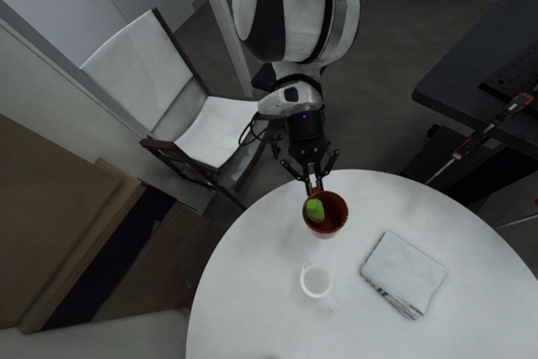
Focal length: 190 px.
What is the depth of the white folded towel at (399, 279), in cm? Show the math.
True size ≈ 15.4 cm
Endpoints: (386, 299), (419, 251)
Size in pixels = √((419 - 386)² + (299 - 251)²) = 58 px
Distance from the camera = focal length · true size / size in pixels = 190 · 15.4 / 58 = 50.4 cm
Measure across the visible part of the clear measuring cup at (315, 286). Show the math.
True size ≈ 7.6 cm
Endpoints: (302, 289), (333, 283)
Size in pixels = √((333 - 302)² + (289 - 283)²) = 32 px
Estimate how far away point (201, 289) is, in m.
0.565
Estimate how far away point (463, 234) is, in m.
0.536
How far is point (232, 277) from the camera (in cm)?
56.7
